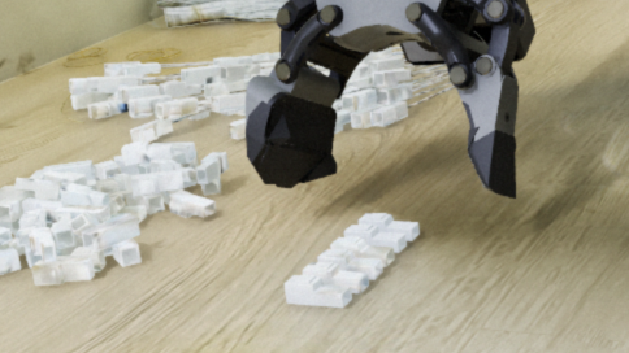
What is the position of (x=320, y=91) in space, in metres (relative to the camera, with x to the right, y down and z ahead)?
(0.003, -0.039, 0.613)

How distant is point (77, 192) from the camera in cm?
63.6

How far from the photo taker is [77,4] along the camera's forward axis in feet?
3.637

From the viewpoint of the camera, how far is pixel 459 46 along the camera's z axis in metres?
0.555

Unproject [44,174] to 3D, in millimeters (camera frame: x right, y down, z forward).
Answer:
(-138, -1, 672)

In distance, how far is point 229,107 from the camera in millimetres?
794

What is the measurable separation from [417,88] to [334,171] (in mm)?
212

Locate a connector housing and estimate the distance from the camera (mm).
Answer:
[64,266], 588 mm

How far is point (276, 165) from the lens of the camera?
601 mm

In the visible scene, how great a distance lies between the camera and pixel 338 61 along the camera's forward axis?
2.002 ft

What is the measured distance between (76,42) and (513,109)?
0.620 metres

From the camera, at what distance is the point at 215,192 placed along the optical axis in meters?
0.685

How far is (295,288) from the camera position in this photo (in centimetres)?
52.9

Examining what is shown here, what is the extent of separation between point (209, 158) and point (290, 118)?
9.5 cm
